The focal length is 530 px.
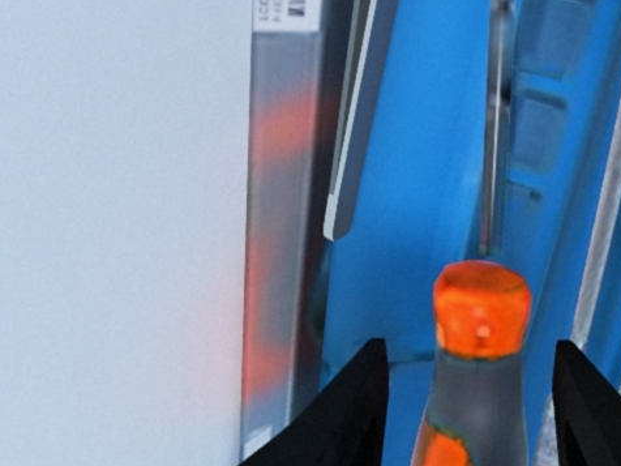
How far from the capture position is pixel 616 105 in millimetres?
81

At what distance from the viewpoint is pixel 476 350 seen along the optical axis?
0.313ft

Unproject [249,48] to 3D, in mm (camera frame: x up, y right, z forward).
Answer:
(34, -8, 103)

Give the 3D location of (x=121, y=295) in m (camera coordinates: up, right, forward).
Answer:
(-0.010, -0.030, 0.112)

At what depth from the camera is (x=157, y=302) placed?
0.116 meters

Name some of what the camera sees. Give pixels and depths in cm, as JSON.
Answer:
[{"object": "orange screwdriver", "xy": [466, 396], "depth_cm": 9.9}]

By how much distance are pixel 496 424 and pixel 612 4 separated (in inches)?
3.17

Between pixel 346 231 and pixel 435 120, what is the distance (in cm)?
3.6

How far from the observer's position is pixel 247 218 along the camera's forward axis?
119 mm

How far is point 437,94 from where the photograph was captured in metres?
0.105

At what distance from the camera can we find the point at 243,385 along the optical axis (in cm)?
14.0

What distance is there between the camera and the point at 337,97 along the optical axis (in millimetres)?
118

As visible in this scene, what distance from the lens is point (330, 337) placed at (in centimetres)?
15.1
